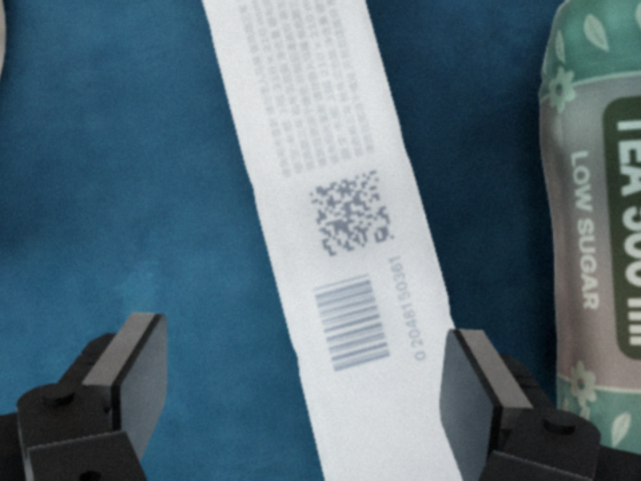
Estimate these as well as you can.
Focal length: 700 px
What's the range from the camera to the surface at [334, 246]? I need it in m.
It's 0.208 m away.
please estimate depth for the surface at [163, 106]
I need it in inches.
Around 11.2 in.
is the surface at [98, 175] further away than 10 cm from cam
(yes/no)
Yes.
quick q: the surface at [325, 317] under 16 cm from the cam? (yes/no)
No.
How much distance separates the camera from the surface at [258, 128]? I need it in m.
Close to 0.209 m.
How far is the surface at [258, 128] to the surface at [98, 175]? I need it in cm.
Around 10.4 cm, point to point.
